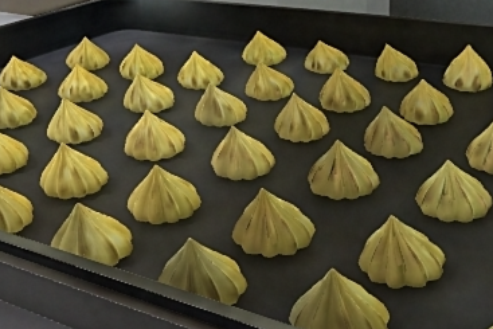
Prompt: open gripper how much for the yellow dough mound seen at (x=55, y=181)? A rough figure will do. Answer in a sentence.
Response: In reality, the yellow dough mound seen at (x=55, y=181) is 0.03 meters wide.

